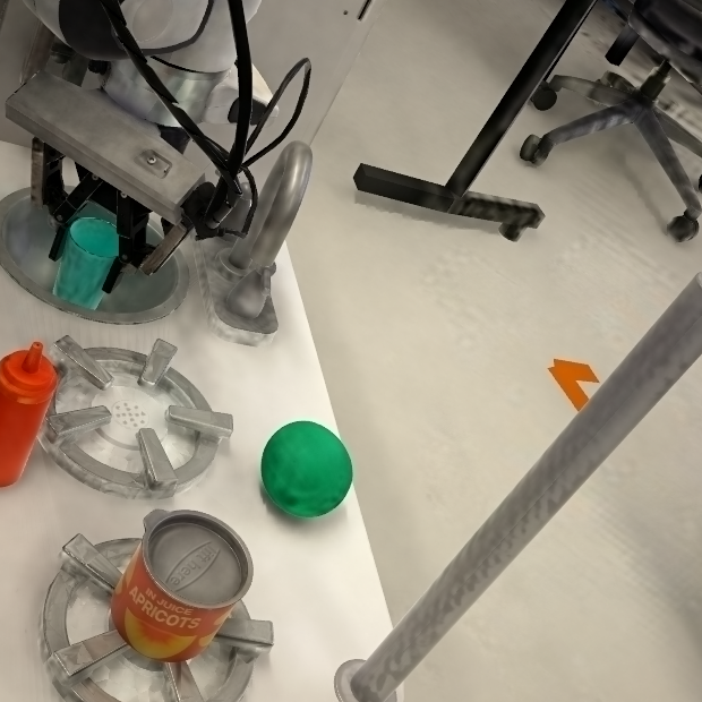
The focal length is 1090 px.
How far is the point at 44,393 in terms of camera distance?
0.629 metres

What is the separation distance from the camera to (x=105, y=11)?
60.5 centimetres

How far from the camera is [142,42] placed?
0.661 m

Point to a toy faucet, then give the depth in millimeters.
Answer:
(274, 221), 794 millimeters

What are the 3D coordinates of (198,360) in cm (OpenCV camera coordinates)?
(-11.9, 0.8, 84.6)

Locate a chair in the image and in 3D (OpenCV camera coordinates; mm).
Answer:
(579,128), at (546, -533, 2600)

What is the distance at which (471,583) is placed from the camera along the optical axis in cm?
60.2

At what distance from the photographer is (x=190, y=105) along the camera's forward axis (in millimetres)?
757

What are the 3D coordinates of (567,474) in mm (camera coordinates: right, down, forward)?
(109, 62, 546)

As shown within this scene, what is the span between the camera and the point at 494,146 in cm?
206.5

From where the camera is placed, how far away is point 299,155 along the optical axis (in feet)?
2.633

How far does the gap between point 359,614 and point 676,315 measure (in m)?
0.343

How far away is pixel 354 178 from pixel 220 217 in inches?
54.17

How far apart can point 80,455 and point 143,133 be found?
220 mm

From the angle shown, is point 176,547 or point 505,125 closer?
point 176,547

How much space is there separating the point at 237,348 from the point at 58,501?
23.2cm

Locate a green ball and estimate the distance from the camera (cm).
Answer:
(323, 480), 73.6 cm

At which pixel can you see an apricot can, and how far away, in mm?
(162,630), 593 mm

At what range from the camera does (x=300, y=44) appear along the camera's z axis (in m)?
0.930

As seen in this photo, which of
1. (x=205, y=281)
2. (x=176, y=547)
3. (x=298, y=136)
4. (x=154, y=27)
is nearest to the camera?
(x=176, y=547)
